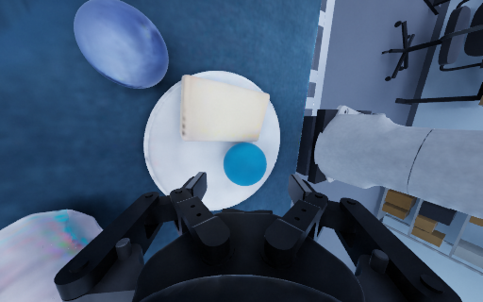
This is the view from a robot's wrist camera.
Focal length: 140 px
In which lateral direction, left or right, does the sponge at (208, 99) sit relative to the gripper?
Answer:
left
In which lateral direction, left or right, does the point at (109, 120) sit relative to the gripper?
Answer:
left
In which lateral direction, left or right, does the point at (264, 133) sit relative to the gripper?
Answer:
right
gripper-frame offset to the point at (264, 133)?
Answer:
right 29 mm / up 36 mm / forward 105 mm
